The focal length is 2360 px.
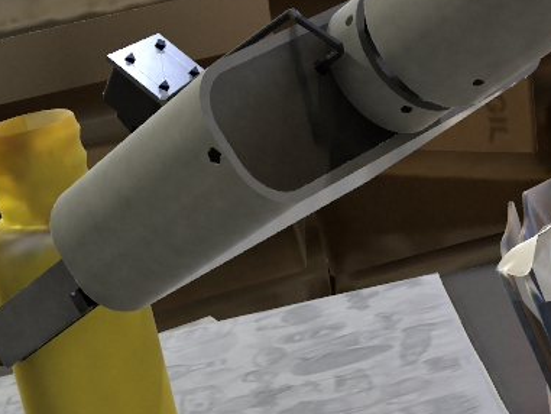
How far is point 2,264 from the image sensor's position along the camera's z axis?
84.4cm

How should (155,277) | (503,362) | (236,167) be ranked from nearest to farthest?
(236,167), (155,277), (503,362)

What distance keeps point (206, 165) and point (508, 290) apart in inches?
9.75

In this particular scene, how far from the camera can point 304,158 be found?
2.306 ft

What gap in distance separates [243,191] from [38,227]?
17.2cm

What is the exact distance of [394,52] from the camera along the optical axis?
2.314 ft

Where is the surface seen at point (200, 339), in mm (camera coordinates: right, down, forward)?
(-42, 74, 1324)

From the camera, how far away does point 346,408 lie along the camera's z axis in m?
1.172

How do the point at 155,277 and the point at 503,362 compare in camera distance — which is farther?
the point at 503,362

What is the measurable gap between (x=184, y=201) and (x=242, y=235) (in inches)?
0.82

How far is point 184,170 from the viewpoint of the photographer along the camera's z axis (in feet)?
2.284

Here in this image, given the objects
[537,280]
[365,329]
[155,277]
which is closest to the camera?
[155,277]

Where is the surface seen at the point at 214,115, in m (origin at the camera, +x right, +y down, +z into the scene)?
(-0.018, -0.027, 0.688)

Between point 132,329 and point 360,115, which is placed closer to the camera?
point 360,115

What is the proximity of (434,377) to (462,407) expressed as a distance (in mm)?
55

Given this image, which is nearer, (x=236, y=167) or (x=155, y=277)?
(x=236, y=167)

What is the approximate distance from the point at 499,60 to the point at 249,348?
61.6 centimetres

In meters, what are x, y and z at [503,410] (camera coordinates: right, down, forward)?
(0.108, 0.096, 1.109)

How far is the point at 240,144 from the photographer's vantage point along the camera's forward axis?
689 mm

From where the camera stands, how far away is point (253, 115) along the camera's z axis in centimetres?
69.8

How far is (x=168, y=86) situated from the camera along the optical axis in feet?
2.596

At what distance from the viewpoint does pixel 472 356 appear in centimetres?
119.8

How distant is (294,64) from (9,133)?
181 millimetres
